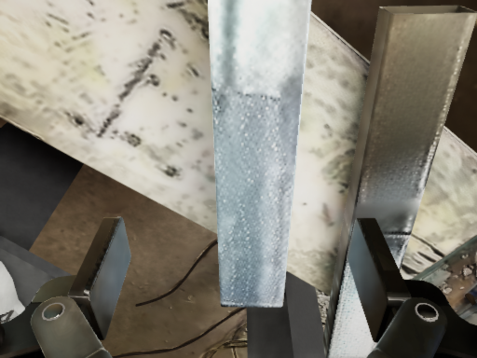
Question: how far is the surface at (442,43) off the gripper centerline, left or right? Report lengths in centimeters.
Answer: 12.2 cm right

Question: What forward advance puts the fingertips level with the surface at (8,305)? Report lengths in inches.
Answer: about 4.7 in

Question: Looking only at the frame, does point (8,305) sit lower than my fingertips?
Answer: yes

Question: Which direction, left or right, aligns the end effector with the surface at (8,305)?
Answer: left

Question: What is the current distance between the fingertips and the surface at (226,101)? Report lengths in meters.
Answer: about 0.091 m

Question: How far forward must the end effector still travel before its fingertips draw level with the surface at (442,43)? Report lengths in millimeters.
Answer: about 114 mm

